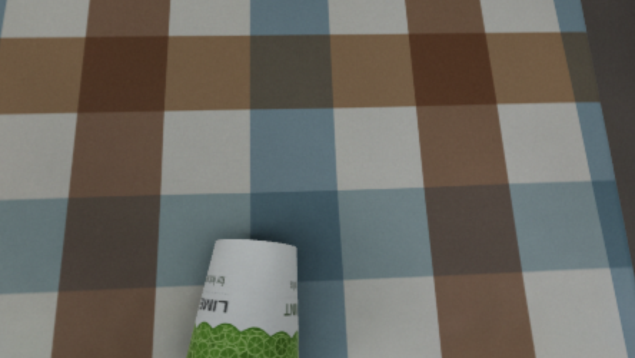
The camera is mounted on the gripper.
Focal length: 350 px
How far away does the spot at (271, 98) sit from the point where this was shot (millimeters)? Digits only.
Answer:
271
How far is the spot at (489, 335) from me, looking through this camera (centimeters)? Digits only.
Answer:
25.5
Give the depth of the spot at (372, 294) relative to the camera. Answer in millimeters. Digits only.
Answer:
253
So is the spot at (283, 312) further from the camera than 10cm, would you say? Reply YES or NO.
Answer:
YES
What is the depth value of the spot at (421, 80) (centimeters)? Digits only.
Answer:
28.2
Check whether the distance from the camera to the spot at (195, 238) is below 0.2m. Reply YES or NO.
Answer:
NO
